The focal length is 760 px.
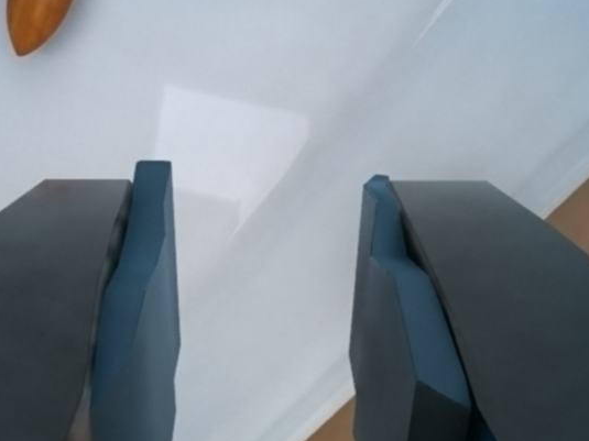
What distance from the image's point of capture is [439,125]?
130 millimetres

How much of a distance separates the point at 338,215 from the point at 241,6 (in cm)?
4.2

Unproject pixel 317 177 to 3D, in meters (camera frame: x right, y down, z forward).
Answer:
(0.005, -0.008, 0.151)

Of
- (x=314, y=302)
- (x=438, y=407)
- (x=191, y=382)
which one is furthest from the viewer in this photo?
(x=191, y=382)

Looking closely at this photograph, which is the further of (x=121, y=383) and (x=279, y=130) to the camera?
(x=279, y=130)

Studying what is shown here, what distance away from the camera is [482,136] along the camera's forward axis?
122 mm

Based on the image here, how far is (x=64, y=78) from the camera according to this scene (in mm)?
144

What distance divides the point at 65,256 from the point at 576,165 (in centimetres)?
7.7

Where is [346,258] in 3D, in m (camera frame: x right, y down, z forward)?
(0.009, 0.007, 0.139)

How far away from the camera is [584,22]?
0.11m

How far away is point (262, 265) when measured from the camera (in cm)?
15.8

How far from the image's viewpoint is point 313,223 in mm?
149

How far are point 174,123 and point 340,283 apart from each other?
4.5 centimetres

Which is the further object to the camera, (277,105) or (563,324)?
(277,105)

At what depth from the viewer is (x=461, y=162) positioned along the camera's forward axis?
12.4 centimetres

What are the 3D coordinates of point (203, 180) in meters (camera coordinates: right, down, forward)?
(-0.019, -0.008, 0.155)

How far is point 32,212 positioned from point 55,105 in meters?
0.09

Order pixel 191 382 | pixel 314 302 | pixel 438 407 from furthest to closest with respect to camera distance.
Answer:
pixel 191 382 > pixel 314 302 > pixel 438 407

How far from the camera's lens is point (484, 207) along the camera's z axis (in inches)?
2.67

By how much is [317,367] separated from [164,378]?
0.07 m

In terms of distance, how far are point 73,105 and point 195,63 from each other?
2.6 cm

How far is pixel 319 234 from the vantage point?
0.480ft

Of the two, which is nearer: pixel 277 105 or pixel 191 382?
pixel 277 105
